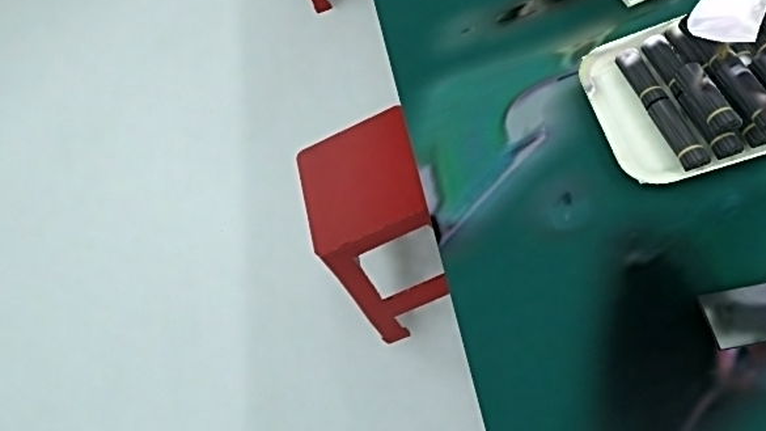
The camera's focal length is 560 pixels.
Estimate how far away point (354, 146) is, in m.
1.279
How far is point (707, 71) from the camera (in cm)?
66.1
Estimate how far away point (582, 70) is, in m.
0.743
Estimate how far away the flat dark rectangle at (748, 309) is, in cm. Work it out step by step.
Physical size ≈ 5.3 cm
Endpoints: (744, 287), (755, 344)
Size in the image = √((755 - 744)² + (344 - 287)²) = 58 px
Depth = focal length · physical size / size in the image = 560 · 5.3 / 58 = 51.2 cm
